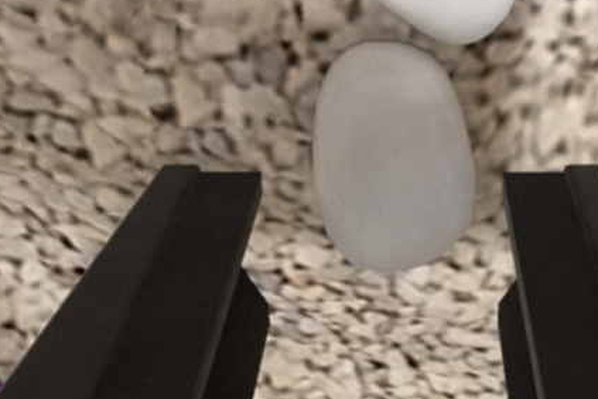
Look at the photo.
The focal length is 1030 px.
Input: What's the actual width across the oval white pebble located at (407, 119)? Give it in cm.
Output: 2.1 centimeters wide.
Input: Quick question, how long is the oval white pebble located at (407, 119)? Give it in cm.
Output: It comes to about 3.2 centimeters.
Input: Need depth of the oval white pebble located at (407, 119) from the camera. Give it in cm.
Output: It's roughly 13.0 centimeters from the lens.
